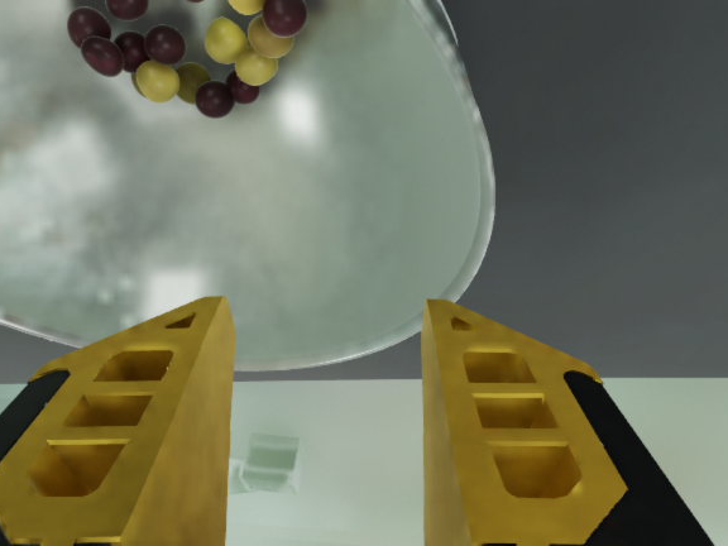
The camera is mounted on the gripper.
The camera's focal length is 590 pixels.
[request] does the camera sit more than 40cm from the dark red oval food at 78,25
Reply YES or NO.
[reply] NO
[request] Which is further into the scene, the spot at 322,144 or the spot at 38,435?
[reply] the spot at 322,144
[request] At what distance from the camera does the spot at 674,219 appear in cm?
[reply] 27.0cm
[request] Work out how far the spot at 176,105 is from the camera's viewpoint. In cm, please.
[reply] 23.6cm
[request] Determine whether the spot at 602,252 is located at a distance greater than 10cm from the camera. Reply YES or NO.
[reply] YES
